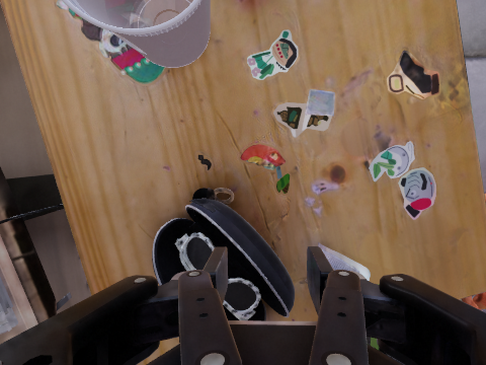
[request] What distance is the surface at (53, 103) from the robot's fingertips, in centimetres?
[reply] 31.3 centimetres.
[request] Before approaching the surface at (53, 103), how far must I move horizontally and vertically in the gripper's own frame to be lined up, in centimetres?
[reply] Left: 23.3 centimetres and up: 11.4 centimetres.
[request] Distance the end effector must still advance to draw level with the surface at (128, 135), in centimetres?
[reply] 18.4 centimetres.
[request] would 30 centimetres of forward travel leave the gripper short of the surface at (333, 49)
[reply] No.
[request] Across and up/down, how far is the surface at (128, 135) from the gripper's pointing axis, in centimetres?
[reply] Left: 15.6 centimetres and up: 8.1 centimetres.
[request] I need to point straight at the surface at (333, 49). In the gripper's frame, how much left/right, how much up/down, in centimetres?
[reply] Right: 8.0 centimetres and up: 18.3 centimetres.
